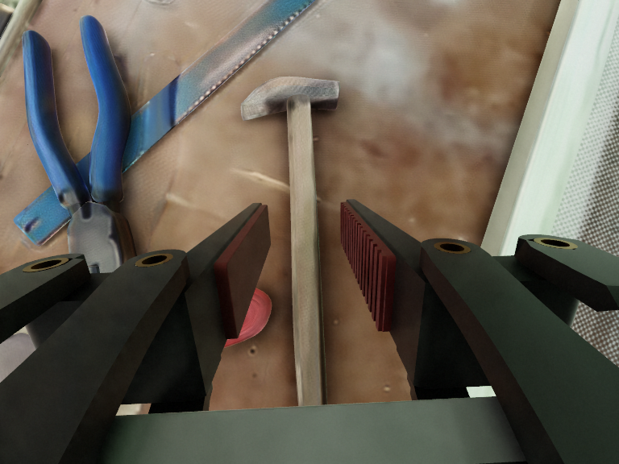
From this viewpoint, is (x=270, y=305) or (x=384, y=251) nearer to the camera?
(x=384, y=251)

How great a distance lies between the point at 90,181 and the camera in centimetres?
15.4

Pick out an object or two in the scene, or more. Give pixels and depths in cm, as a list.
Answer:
- blue hacksaw blade (276, 14): 18.8 cm
- wooden handled hammer (304, 258): 15.1 cm
- blue handled pliers (85, 229): 15.2 cm

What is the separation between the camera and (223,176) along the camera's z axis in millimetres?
173

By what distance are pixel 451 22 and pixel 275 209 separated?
198 millimetres

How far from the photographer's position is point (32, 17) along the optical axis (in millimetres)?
188

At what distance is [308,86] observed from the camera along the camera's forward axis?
0.166 metres

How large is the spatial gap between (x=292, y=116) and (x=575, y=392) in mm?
170

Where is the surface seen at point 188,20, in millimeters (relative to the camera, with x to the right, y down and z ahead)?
(-92, -161, 190)

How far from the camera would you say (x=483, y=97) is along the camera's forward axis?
18.4cm

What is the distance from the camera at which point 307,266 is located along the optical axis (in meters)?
0.151

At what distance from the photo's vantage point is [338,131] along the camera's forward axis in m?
0.179

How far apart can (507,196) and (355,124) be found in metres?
0.111

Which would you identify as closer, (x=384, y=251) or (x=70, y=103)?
(x=384, y=251)

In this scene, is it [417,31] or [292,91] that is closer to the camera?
[292,91]

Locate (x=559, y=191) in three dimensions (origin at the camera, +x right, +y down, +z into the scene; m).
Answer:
(0.154, -0.025, 0.154)

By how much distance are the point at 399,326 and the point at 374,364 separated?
0.393ft

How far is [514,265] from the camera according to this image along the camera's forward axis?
4.9cm
